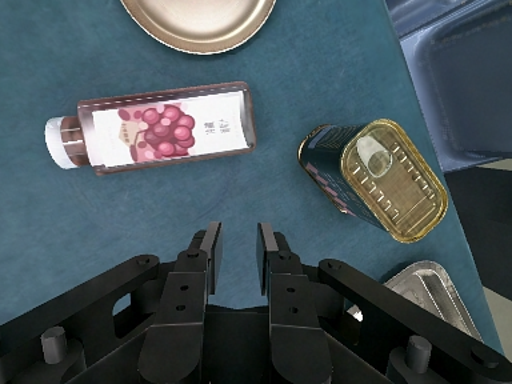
**To center point column 202, row 48 on the gripper's axis, what sideways and vertical motion is required?**
Shift 34 mm to the left and 124 mm up.

**Please say distance from gripper finger tip until point column 506, row 252.**
444 mm from the fingertips.

**Sideways move to line up with point column 464, row 319, please.**
My estimate is 270 mm to the right.

**How far should the end effector advance along its axis to be level with point column 464, row 319?**
149 mm along the approach axis.

